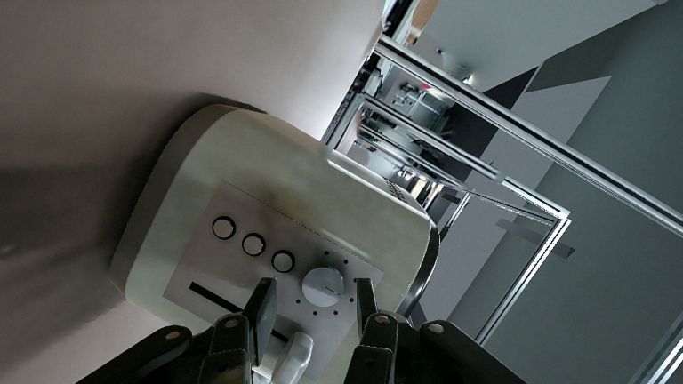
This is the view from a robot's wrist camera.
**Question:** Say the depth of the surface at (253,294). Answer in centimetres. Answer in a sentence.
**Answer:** By my estimate, the surface at (253,294) is 13.6cm from the camera.

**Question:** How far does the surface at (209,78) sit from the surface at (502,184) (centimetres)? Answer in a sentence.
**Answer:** The real-world distance between the surface at (502,184) and the surface at (209,78) is approximately 149.0cm.

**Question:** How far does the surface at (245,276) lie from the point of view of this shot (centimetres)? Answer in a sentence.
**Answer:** Measured from the camera, the surface at (245,276) is 17.3cm away.

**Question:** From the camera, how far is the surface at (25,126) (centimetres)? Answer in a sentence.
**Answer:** The scene depth at the surface at (25,126) is 10.5cm.

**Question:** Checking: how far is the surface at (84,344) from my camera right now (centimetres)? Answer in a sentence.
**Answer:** The distance between the lens and the surface at (84,344) is 22.6cm.

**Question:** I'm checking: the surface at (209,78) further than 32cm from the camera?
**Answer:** No

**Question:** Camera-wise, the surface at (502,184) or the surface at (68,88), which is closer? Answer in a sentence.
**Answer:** For the surface at (502,184) versus the surface at (68,88), closer to the camera is the surface at (68,88).

